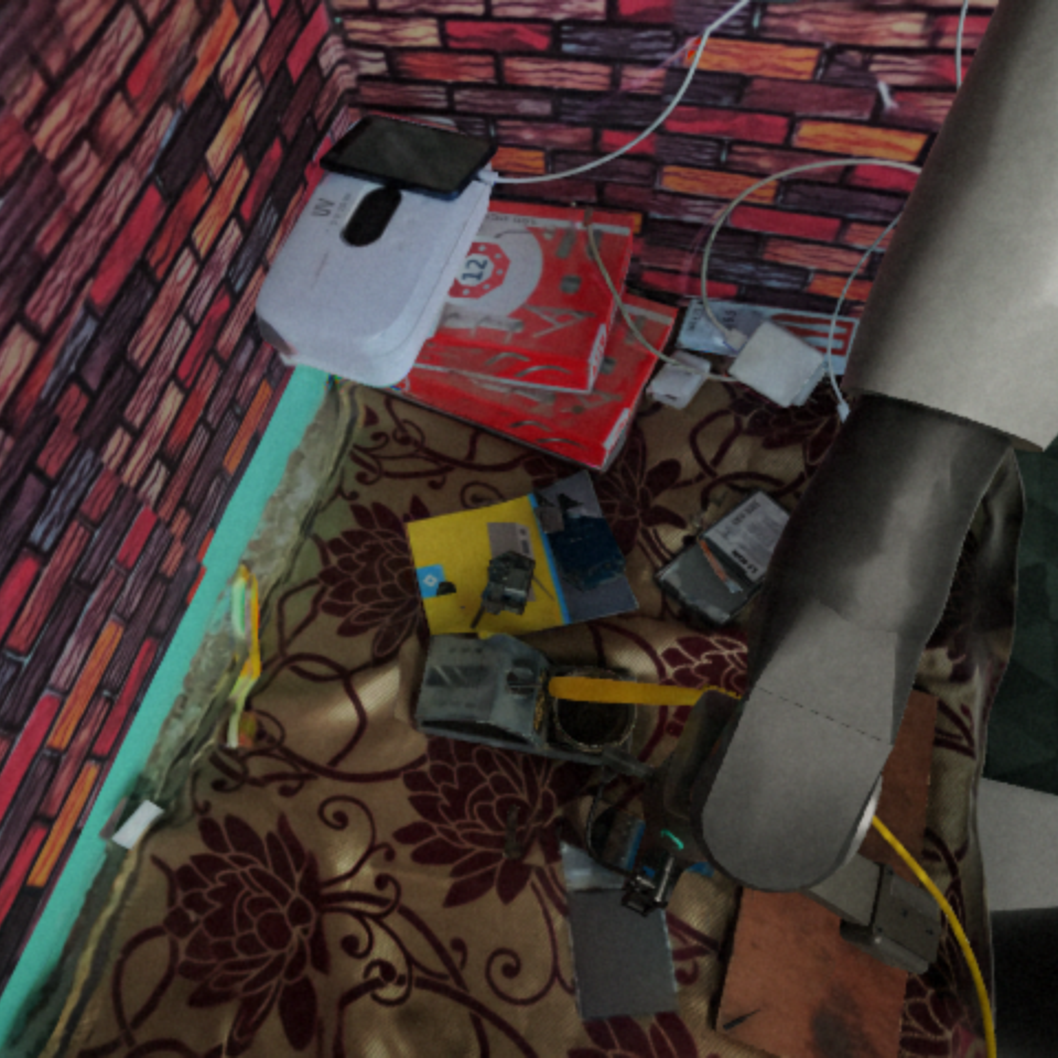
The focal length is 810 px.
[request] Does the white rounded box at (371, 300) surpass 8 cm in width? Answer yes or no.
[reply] yes
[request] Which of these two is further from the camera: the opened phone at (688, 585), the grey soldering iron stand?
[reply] opened phone
